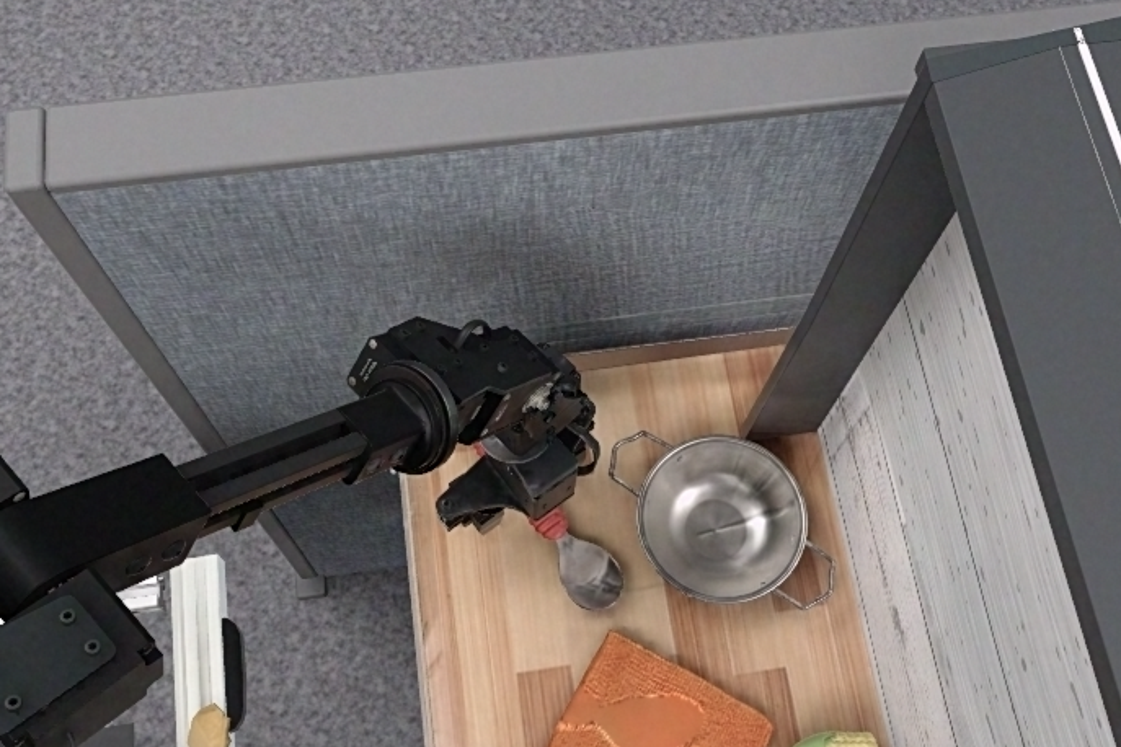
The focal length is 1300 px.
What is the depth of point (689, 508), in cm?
78.0
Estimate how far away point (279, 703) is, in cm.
128.9
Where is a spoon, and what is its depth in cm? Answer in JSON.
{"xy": [578, 561], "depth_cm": 76.1}
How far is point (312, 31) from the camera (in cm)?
161.8
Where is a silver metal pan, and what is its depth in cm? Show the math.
Location: (715, 535)
Opposite edges: (646, 557), (799, 484)
Size in the image = √((799 - 646)² + (557 - 484)²) = 170 px
True size ≈ 10.0 cm
Depth = focal length × true size / size in the image = 1300 × 10.0 / 170 = 76.5 cm
